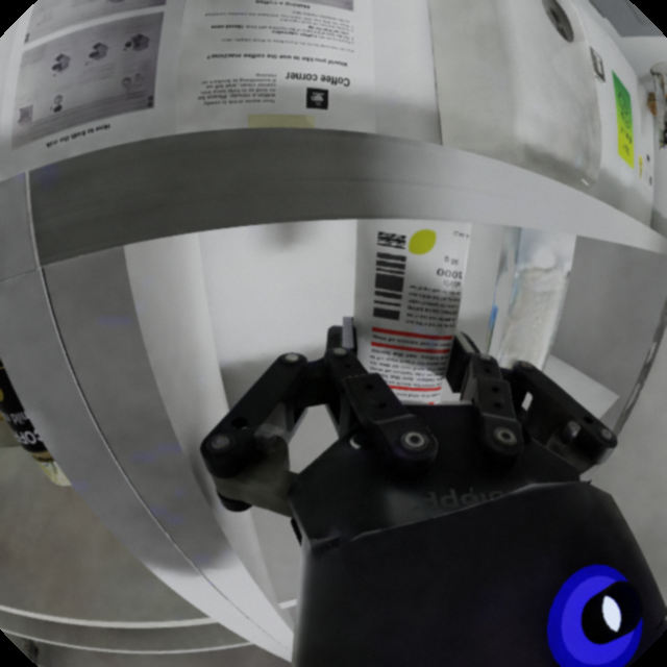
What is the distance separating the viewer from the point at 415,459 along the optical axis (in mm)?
63

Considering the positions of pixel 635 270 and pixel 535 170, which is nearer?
pixel 535 170

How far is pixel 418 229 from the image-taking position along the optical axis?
0.373ft

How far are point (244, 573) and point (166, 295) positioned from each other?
0.112 meters

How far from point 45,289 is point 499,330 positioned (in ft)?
0.722

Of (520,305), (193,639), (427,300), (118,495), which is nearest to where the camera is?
(118,495)

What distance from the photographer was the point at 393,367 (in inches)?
5.68

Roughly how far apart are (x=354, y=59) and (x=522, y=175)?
313 mm

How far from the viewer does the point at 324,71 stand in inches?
9.53

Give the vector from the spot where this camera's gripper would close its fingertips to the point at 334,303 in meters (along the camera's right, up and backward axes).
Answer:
(-0.034, 0.035, -0.193)

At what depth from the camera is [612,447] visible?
0.219 feet

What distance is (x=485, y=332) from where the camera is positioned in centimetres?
49.4

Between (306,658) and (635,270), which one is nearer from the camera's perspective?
(306,658)

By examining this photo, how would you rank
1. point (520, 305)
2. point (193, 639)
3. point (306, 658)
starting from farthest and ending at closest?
1. point (193, 639)
2. point (520, 305)
3. point (306, 658)

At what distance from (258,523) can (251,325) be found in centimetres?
20.5

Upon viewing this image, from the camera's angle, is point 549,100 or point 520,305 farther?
point 549,100

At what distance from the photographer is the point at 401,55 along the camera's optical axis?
0.257 metres

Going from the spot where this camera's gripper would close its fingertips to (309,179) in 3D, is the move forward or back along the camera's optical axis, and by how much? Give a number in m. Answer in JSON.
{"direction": "back", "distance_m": 0.117}

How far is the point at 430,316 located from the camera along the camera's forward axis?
129mm

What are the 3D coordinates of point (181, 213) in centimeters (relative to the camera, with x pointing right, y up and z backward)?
(-2.6, 2.0, -4.5)

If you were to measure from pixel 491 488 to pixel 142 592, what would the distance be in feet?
0.877

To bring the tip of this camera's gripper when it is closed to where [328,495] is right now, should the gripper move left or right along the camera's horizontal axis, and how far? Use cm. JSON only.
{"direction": "left", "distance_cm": 3.6}

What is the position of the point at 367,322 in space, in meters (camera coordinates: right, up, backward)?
(0.015, 0.005, -0.139)

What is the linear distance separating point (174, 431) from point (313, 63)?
13.85 inches

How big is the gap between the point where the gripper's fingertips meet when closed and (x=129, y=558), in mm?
286

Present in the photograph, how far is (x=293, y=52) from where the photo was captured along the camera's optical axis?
0.222m

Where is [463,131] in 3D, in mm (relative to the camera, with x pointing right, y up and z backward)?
(153, 238, -286)
